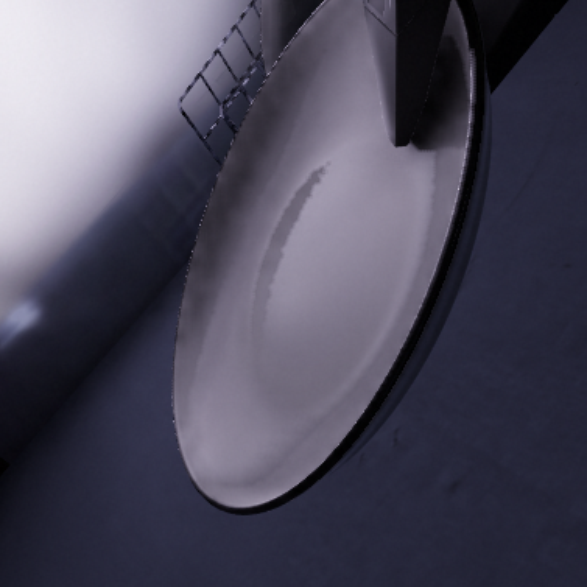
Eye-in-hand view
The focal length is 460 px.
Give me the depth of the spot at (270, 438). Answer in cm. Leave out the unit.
16.3
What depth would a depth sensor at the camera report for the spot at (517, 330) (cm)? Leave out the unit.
28.3
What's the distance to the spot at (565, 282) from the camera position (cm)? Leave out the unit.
29.0
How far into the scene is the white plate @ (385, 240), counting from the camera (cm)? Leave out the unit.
14.9
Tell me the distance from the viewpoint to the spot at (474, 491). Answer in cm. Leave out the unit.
23.3
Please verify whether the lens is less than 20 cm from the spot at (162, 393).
Nope.
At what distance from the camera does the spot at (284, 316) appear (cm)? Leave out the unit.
18.9
